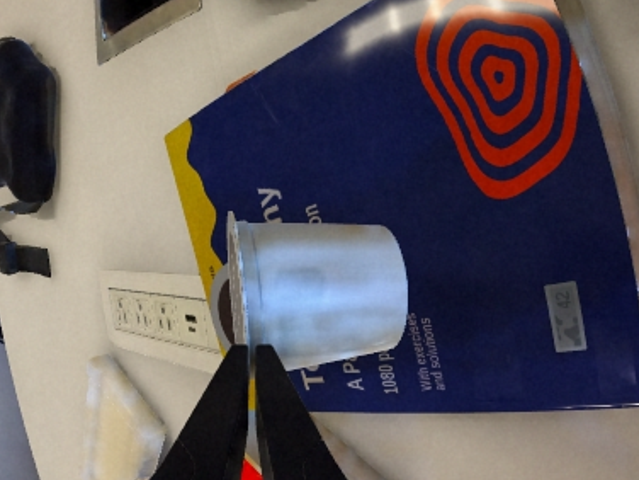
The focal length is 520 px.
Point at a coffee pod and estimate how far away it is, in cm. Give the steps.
Location: (289, 268)
Endpoints: (231, 300), (407, 287)
Span in the image = sqrt((407 - 231)**2 + (300 - 287)**2) = 176 px
Physical span ~ 4.8 cm
Depth = focal length * physical span / span in the image = 520 * 4.8 / 176 = 14.2 cm
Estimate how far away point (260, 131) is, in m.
0.258
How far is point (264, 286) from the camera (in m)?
0.127
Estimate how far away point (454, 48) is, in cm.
17.3
